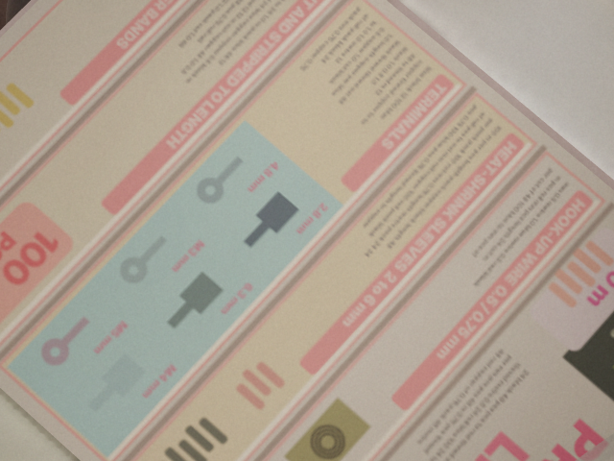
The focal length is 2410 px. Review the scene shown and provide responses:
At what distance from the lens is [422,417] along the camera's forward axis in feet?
3.888

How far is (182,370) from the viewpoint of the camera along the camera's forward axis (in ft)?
3.922

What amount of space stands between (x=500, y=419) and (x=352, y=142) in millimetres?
166

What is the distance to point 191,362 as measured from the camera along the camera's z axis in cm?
119.7

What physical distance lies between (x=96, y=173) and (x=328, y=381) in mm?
164

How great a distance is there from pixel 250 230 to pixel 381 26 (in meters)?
0.135

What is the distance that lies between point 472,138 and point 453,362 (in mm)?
123

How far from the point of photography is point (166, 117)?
49.17 inches

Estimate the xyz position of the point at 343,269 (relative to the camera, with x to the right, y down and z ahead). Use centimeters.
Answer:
(1.9, 2.0, 121.6)

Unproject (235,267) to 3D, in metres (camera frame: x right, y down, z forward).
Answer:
(-0.036, 0.019, 1.216)

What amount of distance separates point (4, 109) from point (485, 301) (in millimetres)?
269

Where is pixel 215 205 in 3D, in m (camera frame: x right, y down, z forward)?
(-0.047, -0.013, 1.230)

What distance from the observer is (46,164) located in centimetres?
123.9

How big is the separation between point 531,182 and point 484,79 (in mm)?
64

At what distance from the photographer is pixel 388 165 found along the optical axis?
4.060 ft

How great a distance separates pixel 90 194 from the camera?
1.232 metres

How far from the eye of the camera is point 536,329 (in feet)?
3.945

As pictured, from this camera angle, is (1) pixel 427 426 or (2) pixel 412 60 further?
(2) pixel 412 60

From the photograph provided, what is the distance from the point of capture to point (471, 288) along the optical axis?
1.211 meters
